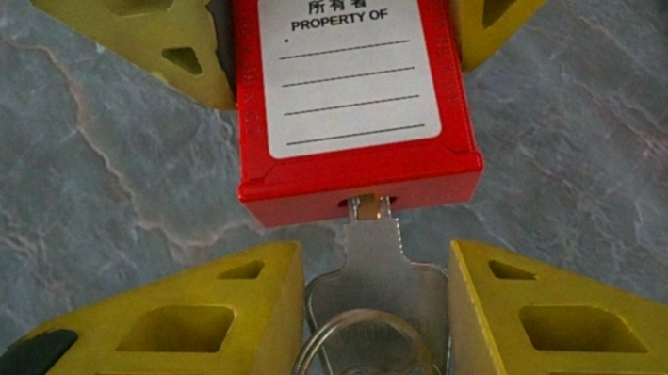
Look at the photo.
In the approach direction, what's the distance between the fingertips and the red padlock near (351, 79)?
19 millimeters
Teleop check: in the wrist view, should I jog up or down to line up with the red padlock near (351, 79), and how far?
up: 22 millimeters
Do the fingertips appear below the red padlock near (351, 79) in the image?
yes
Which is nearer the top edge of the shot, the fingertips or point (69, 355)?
the fingertips
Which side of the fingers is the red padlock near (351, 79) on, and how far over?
left: 5 millimeters
